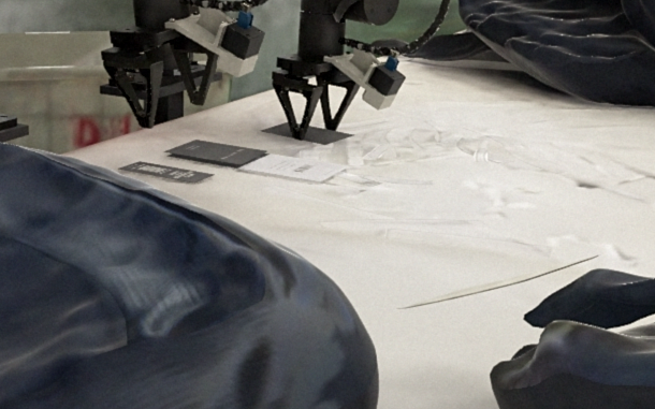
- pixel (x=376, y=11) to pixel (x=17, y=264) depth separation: 55 cm
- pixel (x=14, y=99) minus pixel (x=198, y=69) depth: 71 cm
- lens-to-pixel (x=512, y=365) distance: 50 cm
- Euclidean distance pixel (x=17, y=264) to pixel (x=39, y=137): 181 cm
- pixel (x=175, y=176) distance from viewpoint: 102 cm
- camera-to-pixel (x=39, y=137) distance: 229 cm
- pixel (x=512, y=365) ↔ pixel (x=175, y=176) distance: 59 cm
